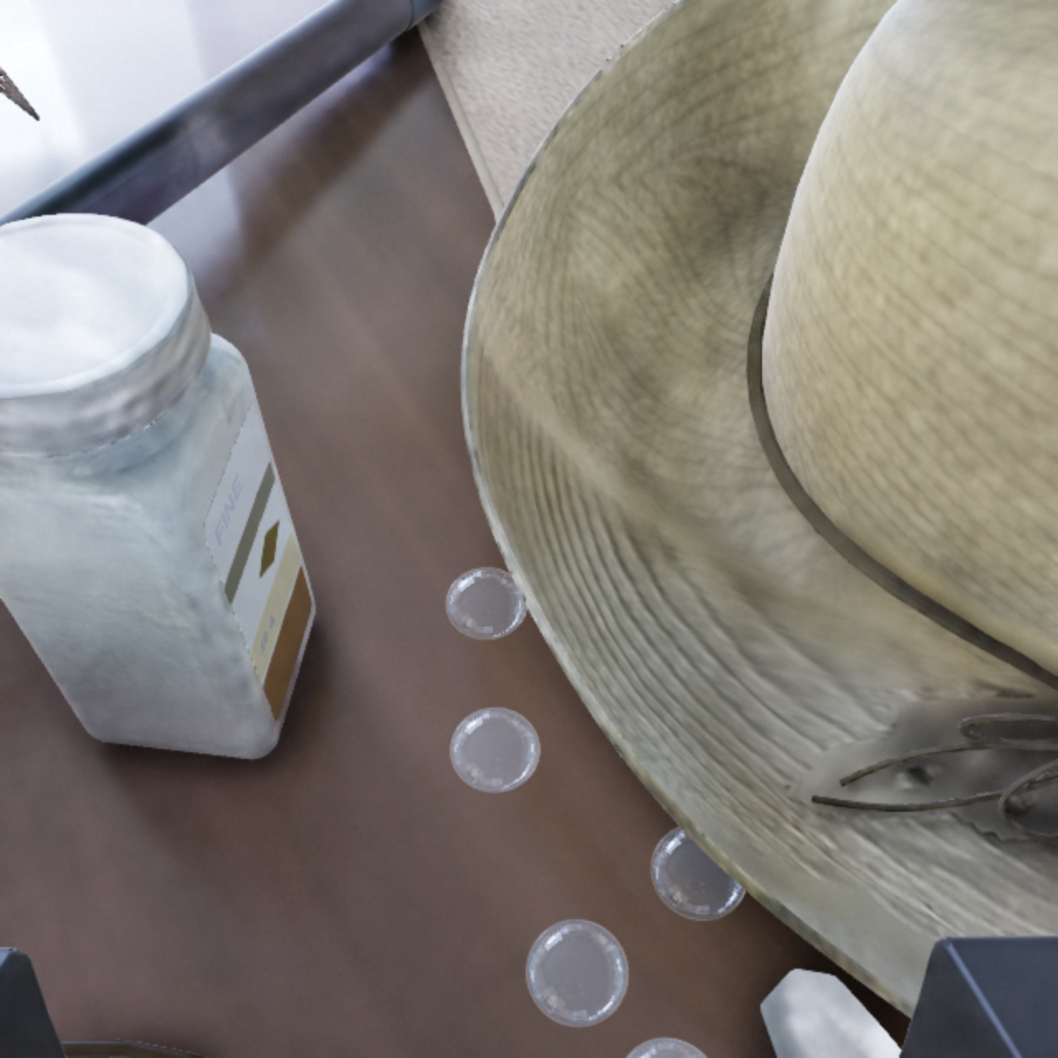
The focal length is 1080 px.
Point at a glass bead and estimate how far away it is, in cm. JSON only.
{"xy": [571, 949], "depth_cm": 19.8}
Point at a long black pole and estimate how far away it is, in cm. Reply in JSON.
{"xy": [220, 108], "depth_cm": 33.9}
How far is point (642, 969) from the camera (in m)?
0.205
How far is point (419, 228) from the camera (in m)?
0.352
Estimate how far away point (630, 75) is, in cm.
28.9
